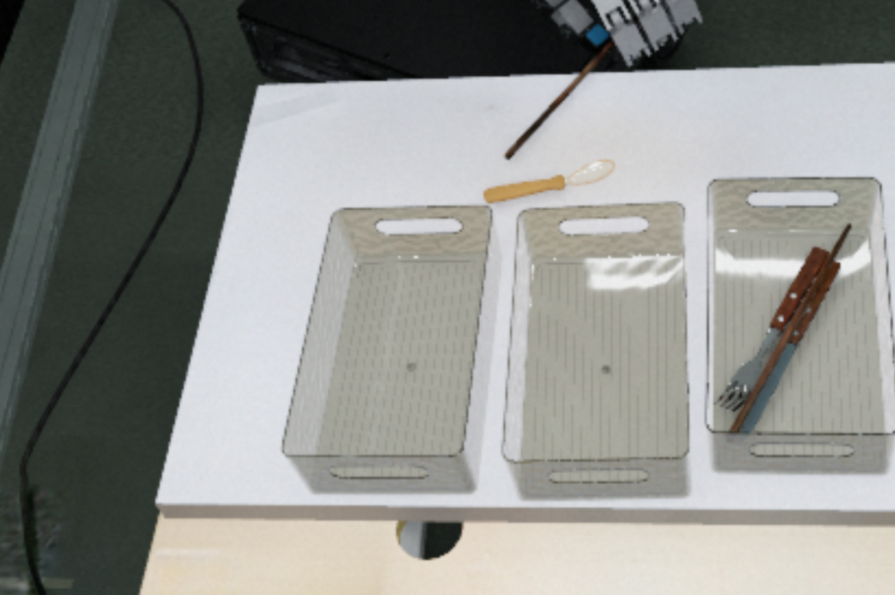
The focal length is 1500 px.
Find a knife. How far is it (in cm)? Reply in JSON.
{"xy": [793, 342], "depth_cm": 131.8}
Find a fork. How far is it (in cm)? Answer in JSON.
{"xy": [745, 375], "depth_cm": 130.8}
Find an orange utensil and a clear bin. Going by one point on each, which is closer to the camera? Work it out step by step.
Orange utensil: pixel (495, 193), depth ≈ 147.4 cm
Clear bin: pixel (852, 368), depth ≈ 130.2 cm
Compare the depths: 130.2 < 147.4
Answer: clear bin
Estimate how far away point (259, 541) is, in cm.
130.7
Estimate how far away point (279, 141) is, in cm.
157.1
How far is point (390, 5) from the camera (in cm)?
211.4
